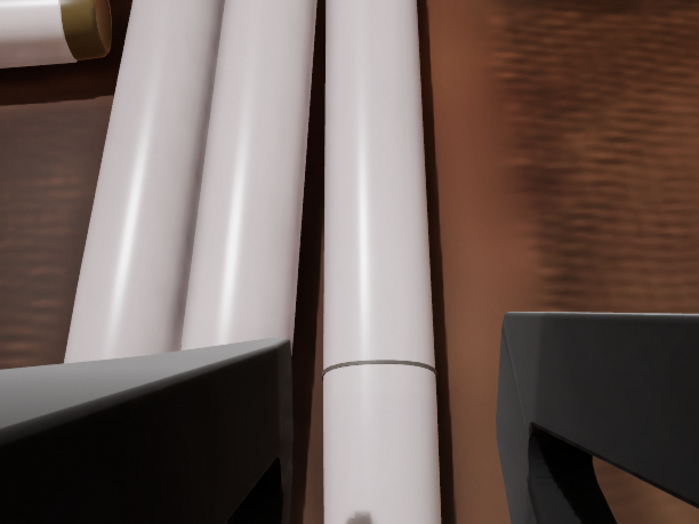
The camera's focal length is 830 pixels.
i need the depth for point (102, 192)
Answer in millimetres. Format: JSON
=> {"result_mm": 126}
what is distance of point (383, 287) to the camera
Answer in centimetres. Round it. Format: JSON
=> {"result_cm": 12}
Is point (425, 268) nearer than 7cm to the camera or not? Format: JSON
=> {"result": false}
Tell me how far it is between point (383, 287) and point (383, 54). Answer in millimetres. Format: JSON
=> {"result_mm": 41}
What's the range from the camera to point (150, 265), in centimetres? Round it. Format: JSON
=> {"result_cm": 12}
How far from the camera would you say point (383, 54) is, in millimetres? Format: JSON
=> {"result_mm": 134}
